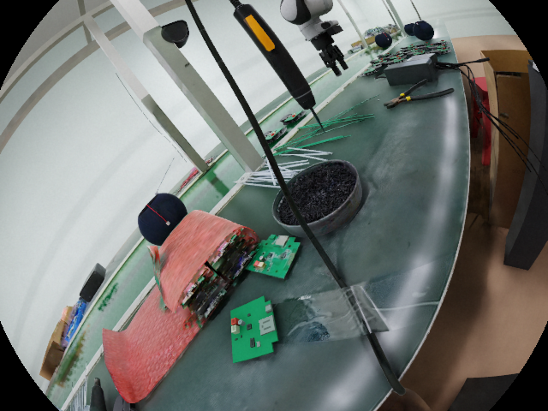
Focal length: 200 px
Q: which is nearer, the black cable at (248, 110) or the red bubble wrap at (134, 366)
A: It looks like the black cable is nearer.
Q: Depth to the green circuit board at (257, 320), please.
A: It's about 6.7 in away.
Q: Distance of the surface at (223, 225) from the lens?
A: The camera is 10.2 in from the surface at (223, 225).
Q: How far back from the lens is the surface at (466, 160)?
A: Around 6.0 in.
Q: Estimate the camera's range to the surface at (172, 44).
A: It's about 11.6 in away.
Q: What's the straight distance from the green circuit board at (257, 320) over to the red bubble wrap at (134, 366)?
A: 9.8 in
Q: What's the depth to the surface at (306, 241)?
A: Roughly 8.7 in.
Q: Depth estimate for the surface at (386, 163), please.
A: 9.1 in from the camera.
